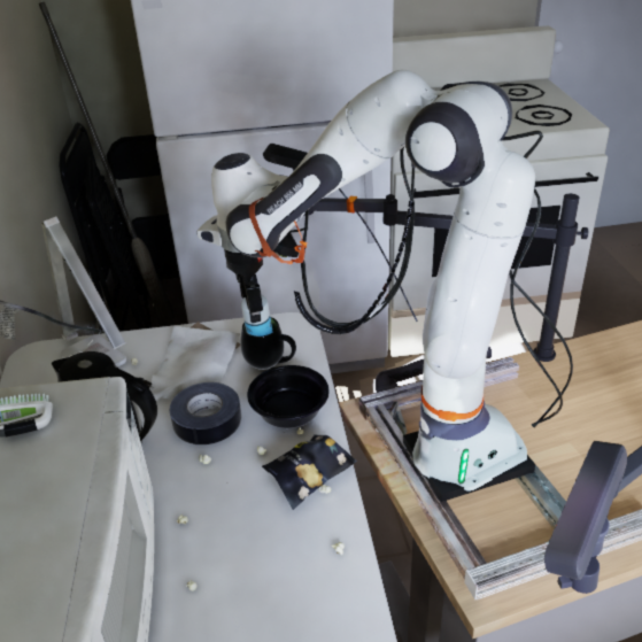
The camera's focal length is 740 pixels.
- What distance separates the black bowl seen at (278, 402) from the popcorn bag seen at (295, 485)?
- ~1.0 ft.
- What distance separates the white green brush seen at (22, 410) from the black mug seen at (267, 355)?
- ~2.1 ft.
- What distance separates point (240, 374) from point (269, 419)?
- ~0.7 ft.
- What distance separates point (31, 374) from point (470, 527)?
- ~3.6 ft.
- What distance separates point (248, 423) from point (310, 619)?
- ~1.7 ft.
- How far does the black bowl seen at (278, 402) lie from the point of view of this shot?
- ~5.5 ft.
- Work out how far the black mug seen at (267, 355) is from the camera's viewpoint.
- ~5.7 ft.
- Tell me the distance from the camera to the white green brush seen at (22, 410).
- ~3.9 ft.
